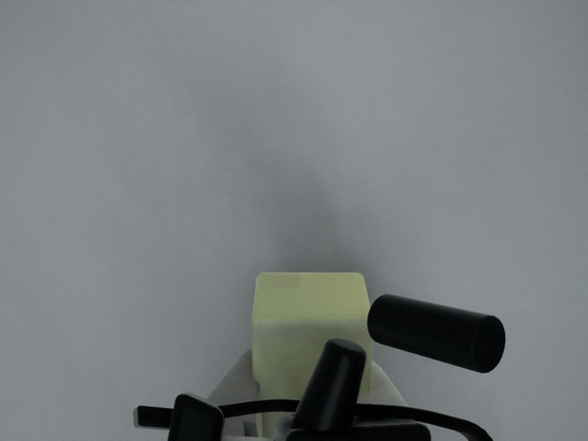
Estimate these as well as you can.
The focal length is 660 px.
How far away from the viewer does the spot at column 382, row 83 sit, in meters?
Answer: approximately 0.151 metres
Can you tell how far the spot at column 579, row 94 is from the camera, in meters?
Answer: approximately 0.153 metres
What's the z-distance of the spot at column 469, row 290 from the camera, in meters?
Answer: approximately 0.172 metres
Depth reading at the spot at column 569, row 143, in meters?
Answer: approximately 0.157 metres
